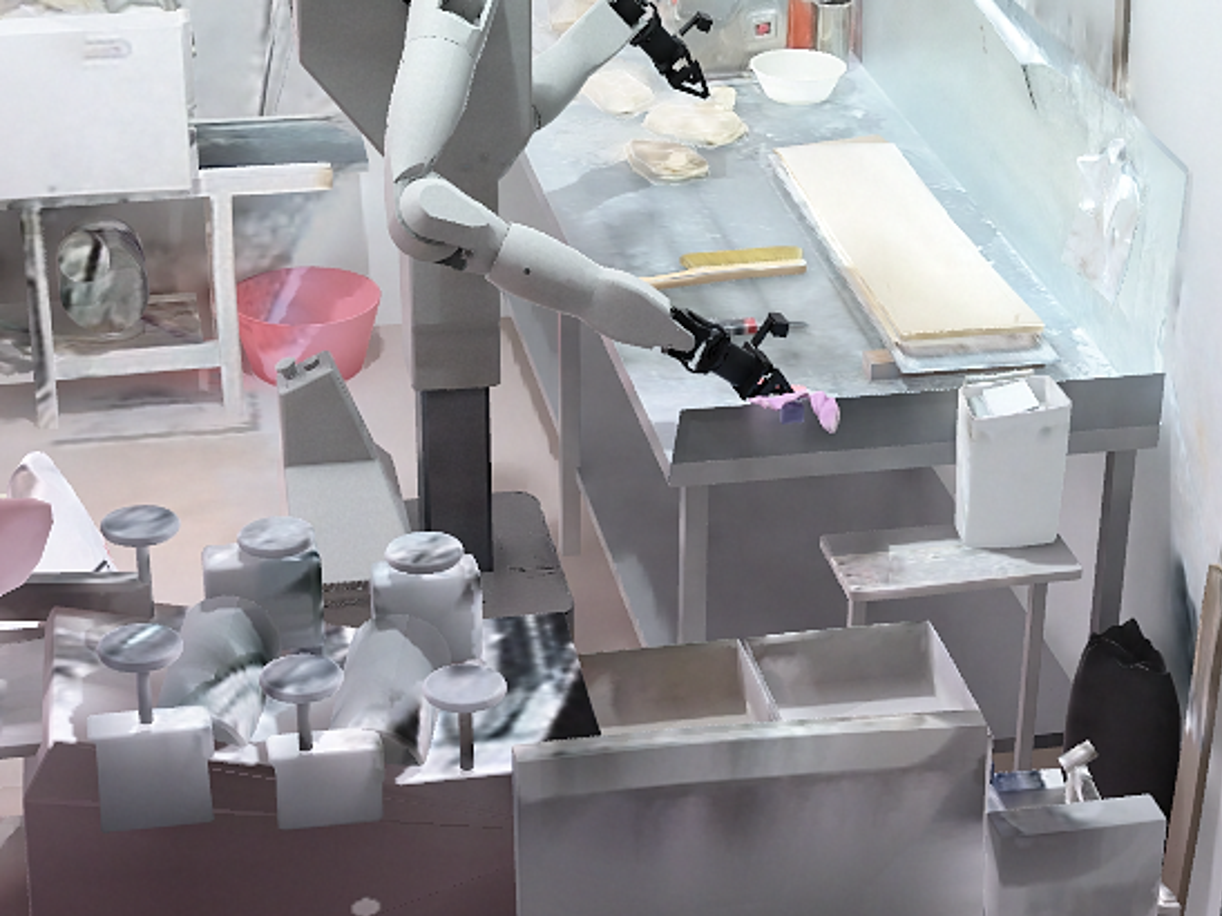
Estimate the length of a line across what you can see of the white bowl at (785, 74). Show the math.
True span: about 16.8 cm
Edges: (757, 77), (839, 77)
Span in pixels = 839 - 757 = 82 px
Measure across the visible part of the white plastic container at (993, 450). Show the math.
True span: about 16.8 cm
Edges: (956, 461), (1065, 461)
Span in pixels = 1065 - 956 = 109 px
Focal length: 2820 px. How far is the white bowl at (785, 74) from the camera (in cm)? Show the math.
Depth = focal length * true span / span in pixels = 2820 * 16.8 / 82 = 577.8 cm
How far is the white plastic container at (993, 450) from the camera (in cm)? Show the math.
Depth = focal length * true span / span in pixels = 2820 * 16.8 / 109 = 434.6 cm
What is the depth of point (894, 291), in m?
4.822
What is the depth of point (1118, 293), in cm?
452.8
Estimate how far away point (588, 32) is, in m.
5.116
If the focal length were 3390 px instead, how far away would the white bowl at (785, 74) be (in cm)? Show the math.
Depth = focal length * true span / span in pixels = 3390 * 16.8 / 82 = 694.5 cm
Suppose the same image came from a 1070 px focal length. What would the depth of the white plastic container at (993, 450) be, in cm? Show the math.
Depth = focal length * true span / span in pixels = 1070 * 16.8 / 109 = 164.9 cm
